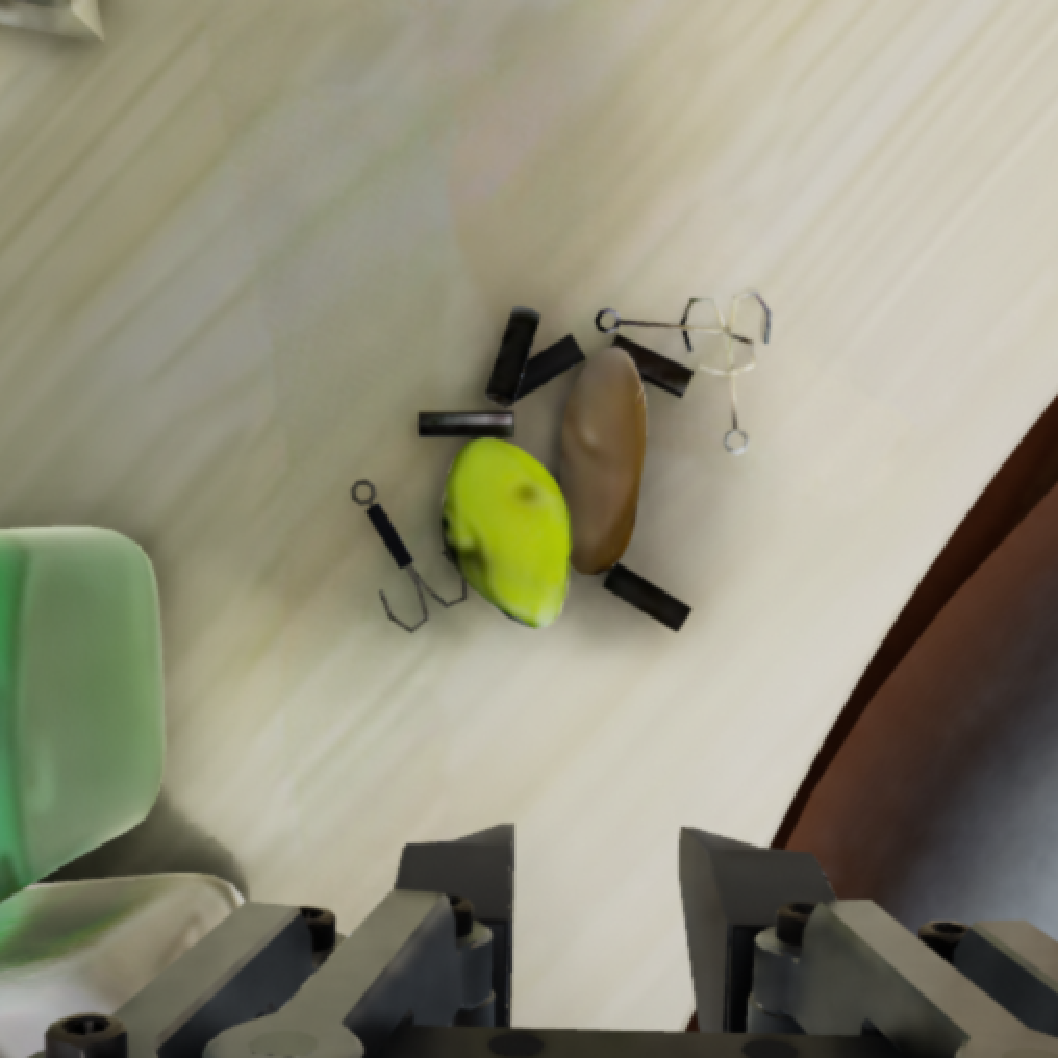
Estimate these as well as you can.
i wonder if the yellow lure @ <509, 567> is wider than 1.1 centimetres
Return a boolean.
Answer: True
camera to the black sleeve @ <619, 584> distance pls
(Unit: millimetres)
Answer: 298
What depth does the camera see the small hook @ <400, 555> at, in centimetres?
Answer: 29.9
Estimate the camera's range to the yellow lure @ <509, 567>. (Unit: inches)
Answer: 11.5
